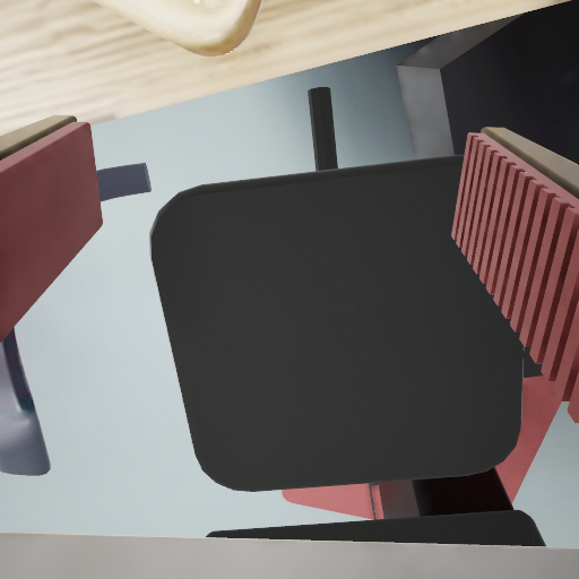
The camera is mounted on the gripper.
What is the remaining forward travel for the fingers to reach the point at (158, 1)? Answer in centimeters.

8.0 centimetres

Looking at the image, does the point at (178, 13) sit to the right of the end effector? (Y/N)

N

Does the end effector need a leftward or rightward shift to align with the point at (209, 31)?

Left

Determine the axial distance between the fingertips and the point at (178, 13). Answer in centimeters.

7.9 centimetres

